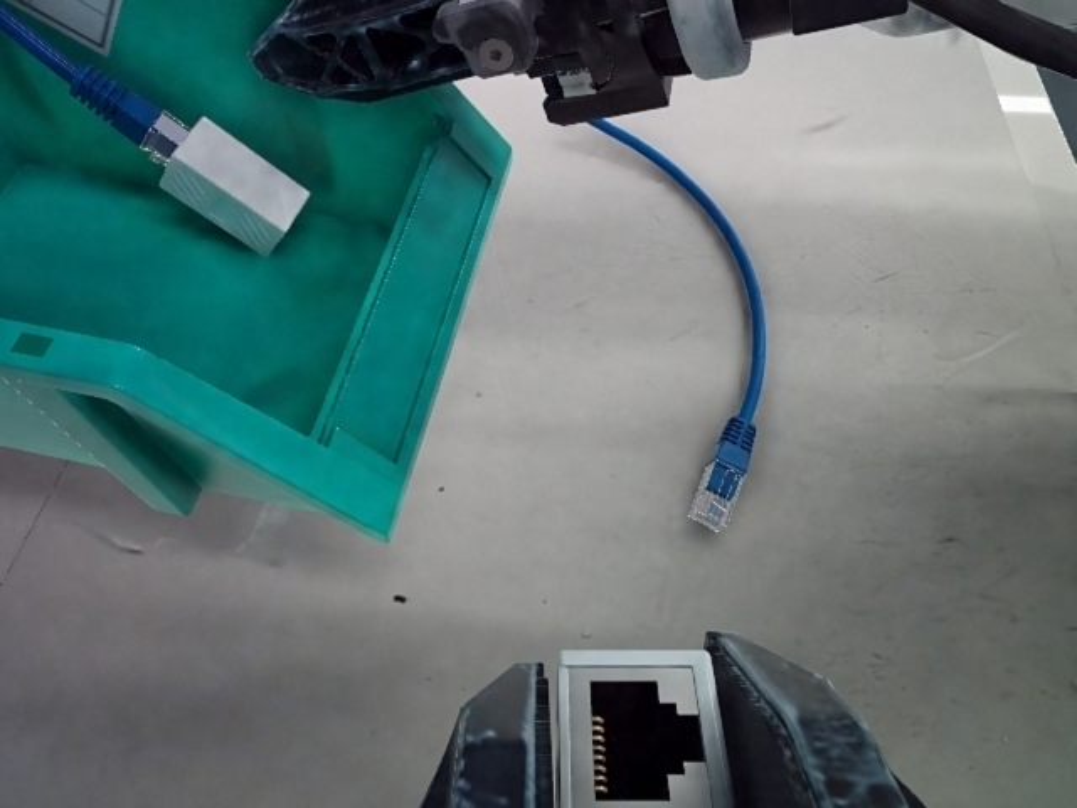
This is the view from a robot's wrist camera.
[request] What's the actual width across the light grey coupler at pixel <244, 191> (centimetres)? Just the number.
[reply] 2.4
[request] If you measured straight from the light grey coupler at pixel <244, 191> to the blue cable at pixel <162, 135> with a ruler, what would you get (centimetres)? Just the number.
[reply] 2.5
